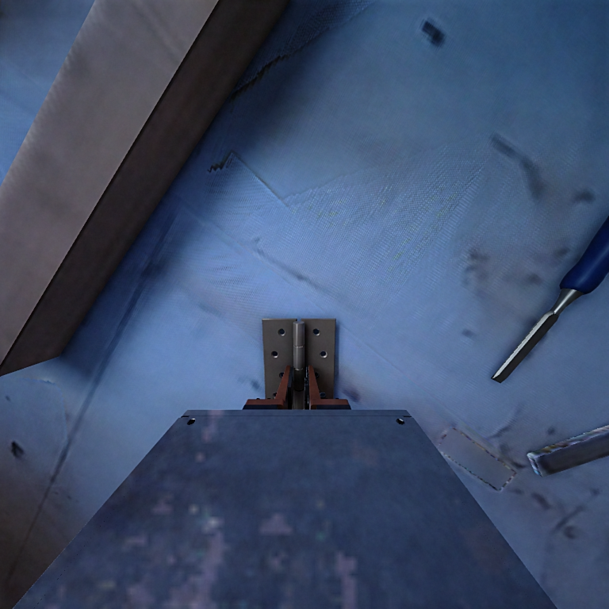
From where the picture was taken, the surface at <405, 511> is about 3 inches away.
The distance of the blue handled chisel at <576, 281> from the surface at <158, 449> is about 14 inches.
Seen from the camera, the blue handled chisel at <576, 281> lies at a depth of 7 inches.
